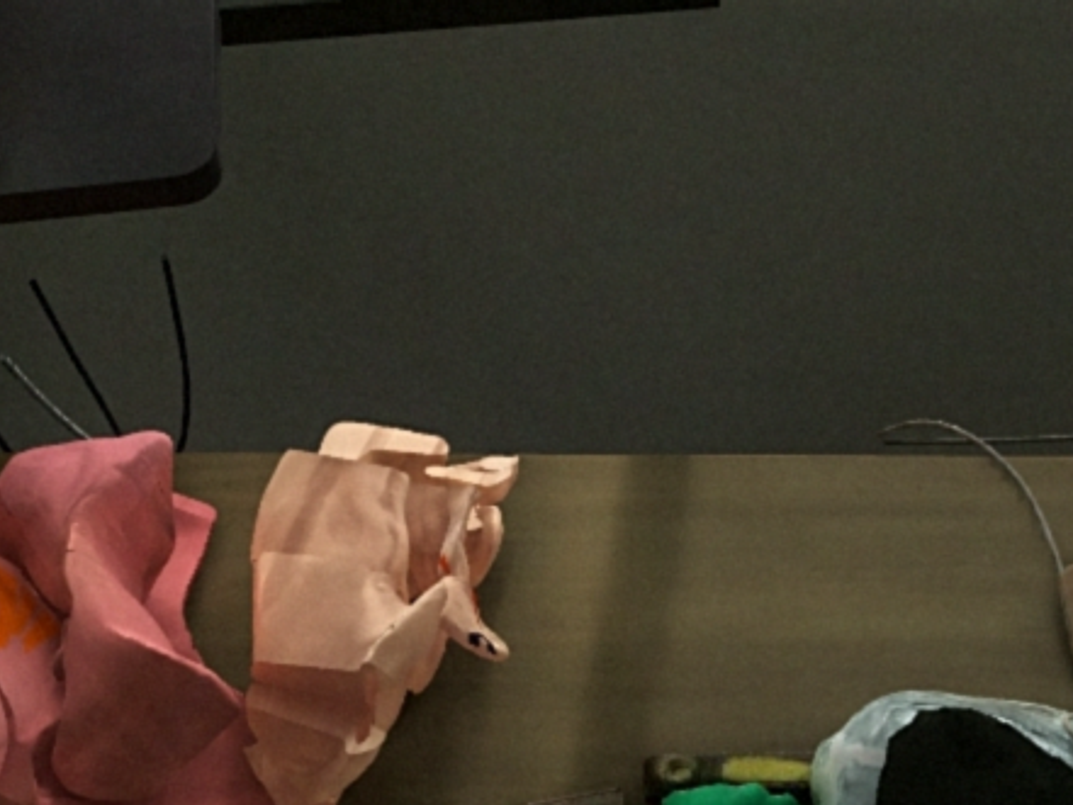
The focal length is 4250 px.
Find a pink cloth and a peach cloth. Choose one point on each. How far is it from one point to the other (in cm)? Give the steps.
Pink cloth: at (83, 725), depth ≈ 193.4 cm
Peach cloth: at (332, 655), depth ≈ 194.7 cm
Gap in the image plane ≈ 11.7 cm
Depth gap = 194.7 - 193.4 = 1.3 cm
Distance = sqrt(gap in the image plane^2 + depth gap^2) = sqrt(11.7^2 + 1.3^2) = 11.8 cm
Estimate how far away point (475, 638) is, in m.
1.958
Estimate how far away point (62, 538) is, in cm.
198.6
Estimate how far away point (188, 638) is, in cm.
204.3
